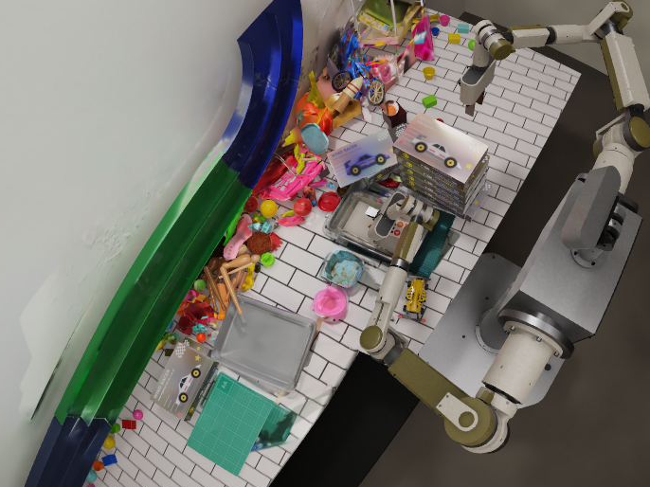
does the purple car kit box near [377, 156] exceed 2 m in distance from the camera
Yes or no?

no

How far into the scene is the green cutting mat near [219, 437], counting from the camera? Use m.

1.29

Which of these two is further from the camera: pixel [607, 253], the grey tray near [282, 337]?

grey tray near [282, 337]

